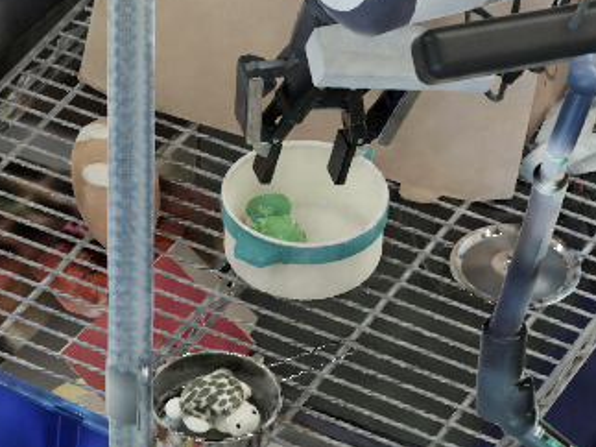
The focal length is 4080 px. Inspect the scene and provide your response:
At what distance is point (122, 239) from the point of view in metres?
2.23

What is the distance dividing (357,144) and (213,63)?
21.9cm

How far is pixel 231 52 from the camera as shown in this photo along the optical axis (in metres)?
3.20

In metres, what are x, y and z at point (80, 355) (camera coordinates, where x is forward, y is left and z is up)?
(3.293, 0.176, -0.107)

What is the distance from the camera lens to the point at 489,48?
7.466 ft

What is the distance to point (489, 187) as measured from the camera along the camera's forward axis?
313.9cm

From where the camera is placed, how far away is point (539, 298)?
3059 millimetres

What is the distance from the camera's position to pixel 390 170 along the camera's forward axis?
316.1 centimetres

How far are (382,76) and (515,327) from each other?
1.622ft

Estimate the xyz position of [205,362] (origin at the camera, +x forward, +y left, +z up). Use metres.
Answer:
(2.964, 0.067, -0.101)

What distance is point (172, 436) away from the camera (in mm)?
2901

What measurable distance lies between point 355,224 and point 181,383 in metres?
0.23

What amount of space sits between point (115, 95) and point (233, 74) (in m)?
1.03

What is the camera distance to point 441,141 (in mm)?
3148

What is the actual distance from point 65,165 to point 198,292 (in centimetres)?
75.8

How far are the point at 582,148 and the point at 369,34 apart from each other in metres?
0.42

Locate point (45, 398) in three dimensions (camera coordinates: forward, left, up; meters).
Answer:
(2.757, 0.171, -0.118)

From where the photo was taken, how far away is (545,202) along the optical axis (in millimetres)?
2335
